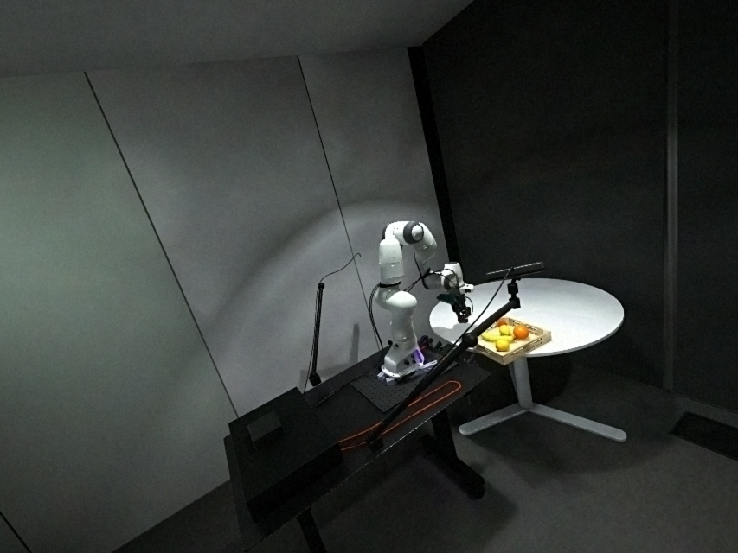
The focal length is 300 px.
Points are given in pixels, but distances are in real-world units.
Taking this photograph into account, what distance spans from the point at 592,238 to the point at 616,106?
745 millimetres

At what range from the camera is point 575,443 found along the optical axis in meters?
1.861

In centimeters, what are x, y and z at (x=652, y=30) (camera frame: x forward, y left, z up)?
(155.3, -129.0, 114.3)

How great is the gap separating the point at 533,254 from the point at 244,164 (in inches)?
85.93

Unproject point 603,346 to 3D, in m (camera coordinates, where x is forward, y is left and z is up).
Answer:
(2.278, -1.581, -0.480)

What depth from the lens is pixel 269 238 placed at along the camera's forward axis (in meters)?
2.040

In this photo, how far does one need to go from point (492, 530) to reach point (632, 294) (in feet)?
5.169

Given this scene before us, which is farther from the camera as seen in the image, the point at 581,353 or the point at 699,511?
the point at 581,353

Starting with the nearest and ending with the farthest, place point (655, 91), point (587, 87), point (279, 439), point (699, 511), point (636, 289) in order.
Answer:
1. point (279, 439)
2. point (699, 511)
3. point (655, 91)
4. point (587, 87)
5. point (636, 289)

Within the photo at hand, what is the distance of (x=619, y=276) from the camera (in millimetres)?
2038

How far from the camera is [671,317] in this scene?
1.938 meters

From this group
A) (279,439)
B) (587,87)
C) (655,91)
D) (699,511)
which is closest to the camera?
(279,439)

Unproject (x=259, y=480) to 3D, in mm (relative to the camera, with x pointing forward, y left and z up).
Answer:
(996, 386, -695)

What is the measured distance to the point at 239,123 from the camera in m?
1.859

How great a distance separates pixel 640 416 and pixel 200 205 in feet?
9.571

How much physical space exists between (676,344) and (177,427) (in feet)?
10.046

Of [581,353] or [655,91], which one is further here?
[581,353]

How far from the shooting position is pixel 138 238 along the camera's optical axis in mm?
1628

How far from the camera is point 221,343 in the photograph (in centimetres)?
193.8

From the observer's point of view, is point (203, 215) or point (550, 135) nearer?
point (203, 215)

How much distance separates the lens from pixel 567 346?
4.951ft

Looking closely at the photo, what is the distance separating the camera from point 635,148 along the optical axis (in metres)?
1.757

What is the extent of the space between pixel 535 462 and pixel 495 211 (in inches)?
68.50
